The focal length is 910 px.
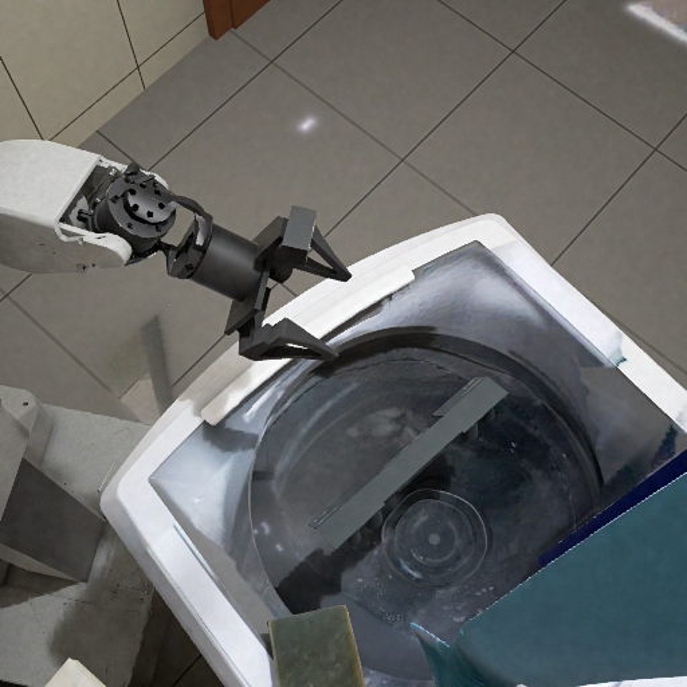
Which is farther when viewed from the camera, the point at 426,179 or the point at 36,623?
the point at 426,179

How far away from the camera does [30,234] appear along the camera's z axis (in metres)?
0.788

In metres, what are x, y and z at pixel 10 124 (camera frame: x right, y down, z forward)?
(-0.744, -0.490, 2.031)

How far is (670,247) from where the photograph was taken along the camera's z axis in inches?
85.98

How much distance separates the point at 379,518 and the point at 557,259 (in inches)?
54.56

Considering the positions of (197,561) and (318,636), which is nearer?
(318,636)

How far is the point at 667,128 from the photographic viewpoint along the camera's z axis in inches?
90.93

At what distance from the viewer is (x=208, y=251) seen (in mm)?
802

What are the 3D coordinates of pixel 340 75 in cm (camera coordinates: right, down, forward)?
(-0.9, -69.4, 236.0)

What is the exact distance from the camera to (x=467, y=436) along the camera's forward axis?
963 mm

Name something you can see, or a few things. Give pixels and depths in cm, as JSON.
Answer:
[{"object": "grey bar", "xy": [350, 506], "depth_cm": 91.8}, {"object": "white washing machine", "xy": [161, 557], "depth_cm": 94.0}]

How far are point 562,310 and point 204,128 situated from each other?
1.479 meters

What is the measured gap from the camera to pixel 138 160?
88.98 inches

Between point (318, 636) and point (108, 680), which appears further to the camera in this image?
point (108, 680)

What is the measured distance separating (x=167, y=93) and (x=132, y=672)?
1429 millimetres

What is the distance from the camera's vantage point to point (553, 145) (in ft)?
7.504

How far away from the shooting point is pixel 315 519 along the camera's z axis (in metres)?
0.938

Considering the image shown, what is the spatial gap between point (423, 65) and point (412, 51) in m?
0.051
